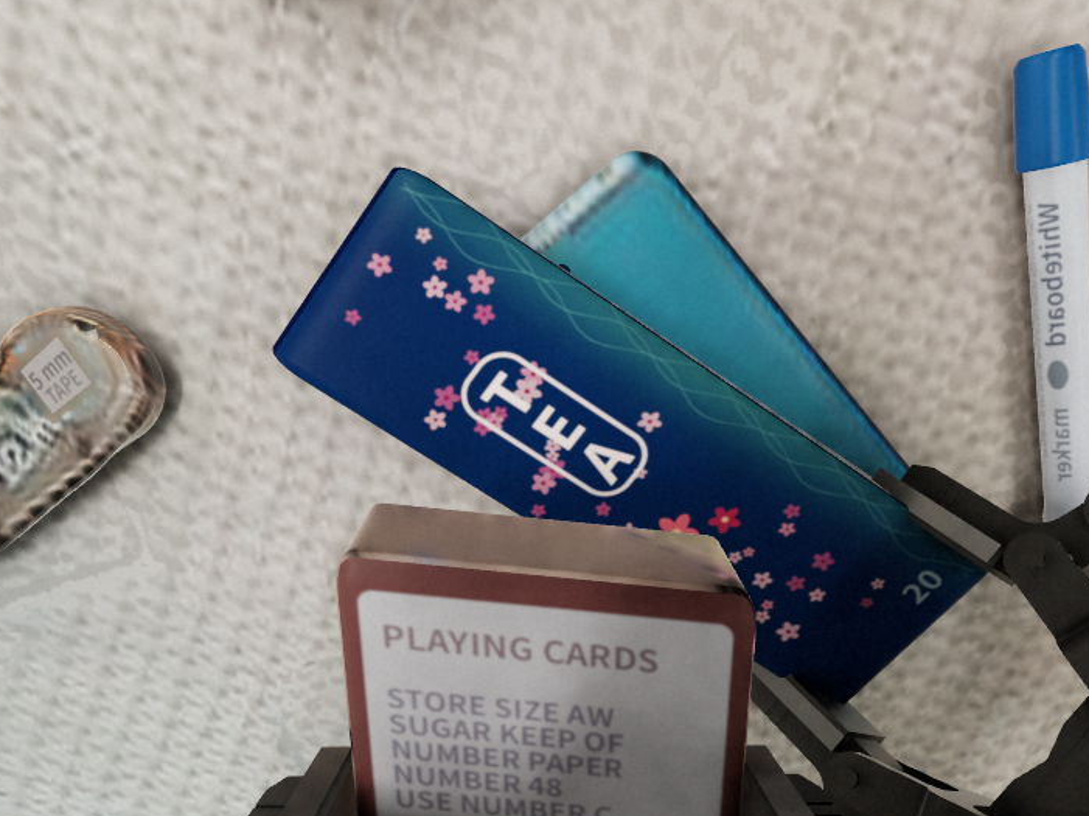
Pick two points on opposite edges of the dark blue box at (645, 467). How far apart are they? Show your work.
Real size ≈ 16.8 cm
Endpoints: (332, 256), (908, 645)
Size in pixels = √((908 − 332)² + (645 − 256)²) = 695 px
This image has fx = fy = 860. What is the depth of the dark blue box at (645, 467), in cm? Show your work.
Depth = focal length × real size / size in pixels = 860 × 16.8 / 695 = 20.8 cm
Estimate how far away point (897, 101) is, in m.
0.22
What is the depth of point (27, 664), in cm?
25.6
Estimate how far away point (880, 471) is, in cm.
21.8
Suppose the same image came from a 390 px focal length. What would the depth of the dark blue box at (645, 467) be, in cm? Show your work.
Depth = focal length × real size / size in pixels = 390 × 16.8 / 695 = 9.4 cm
